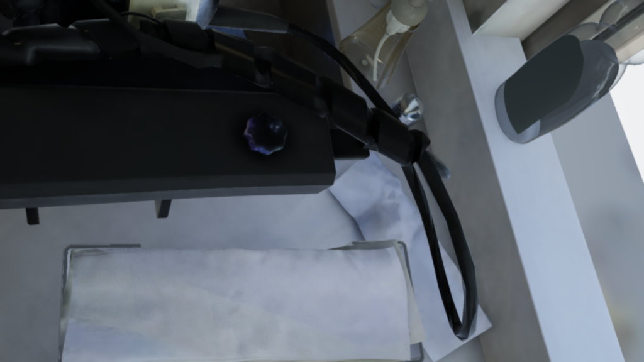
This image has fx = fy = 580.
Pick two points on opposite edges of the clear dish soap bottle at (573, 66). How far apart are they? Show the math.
Real size ≈ 8.1 cm
Edge pixels: (554, 39), (598, 101)
Size in pixels = sqrt((598 - 554)^2 + (101 - 39)^2) = 76 px
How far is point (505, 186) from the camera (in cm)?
64.1
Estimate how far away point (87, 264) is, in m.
0.39
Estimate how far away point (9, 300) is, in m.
0.52
